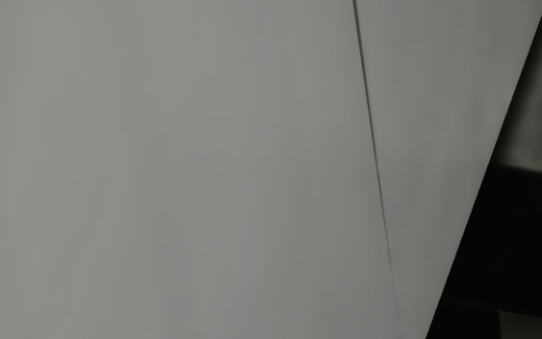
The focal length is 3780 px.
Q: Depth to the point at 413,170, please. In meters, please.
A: 1.65m.
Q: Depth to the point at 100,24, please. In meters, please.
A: 1.23m.
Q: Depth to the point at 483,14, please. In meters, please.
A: 1.73m.
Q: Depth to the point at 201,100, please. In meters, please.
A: 1.35m.
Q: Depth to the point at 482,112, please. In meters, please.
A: 1.76m.
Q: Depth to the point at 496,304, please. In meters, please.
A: 1.87m.
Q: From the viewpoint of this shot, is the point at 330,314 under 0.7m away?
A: No.
